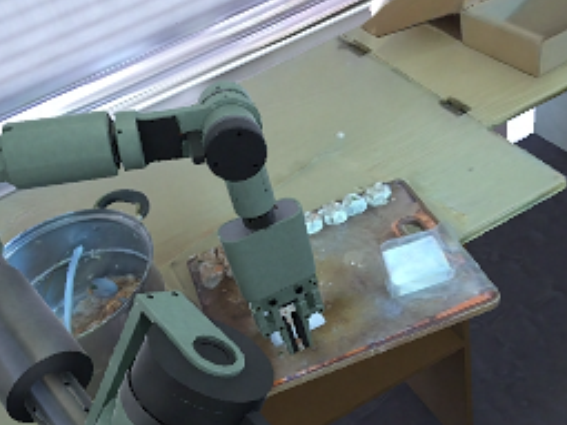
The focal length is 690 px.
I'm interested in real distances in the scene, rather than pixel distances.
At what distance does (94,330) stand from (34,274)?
250mm

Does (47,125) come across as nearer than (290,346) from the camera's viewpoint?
Yes

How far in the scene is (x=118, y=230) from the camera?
100.2cm

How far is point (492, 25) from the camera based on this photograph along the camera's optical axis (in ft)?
4.299

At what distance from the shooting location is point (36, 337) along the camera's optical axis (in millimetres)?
521

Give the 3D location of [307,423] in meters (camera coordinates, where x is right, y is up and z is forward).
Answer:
(0.052, -0.453, 1.439)

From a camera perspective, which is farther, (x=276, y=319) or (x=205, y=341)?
(x=276, y=319)

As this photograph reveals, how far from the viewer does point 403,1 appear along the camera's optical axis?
1.470 meters

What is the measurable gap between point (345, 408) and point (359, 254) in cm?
57.6

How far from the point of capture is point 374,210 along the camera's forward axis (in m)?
1.069

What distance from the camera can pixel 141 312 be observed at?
0.432 metres

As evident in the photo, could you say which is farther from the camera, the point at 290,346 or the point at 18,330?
the point at 290,346

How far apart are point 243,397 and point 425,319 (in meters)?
0.536

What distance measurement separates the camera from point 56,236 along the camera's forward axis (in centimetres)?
101.7

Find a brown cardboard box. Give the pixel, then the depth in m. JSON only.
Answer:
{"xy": [512, 36], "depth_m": 1.275}

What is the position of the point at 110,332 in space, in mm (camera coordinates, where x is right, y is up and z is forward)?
(-217, -150, 846)

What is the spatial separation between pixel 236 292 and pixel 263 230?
262 millimetres

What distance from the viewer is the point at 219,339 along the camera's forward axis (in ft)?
1.403
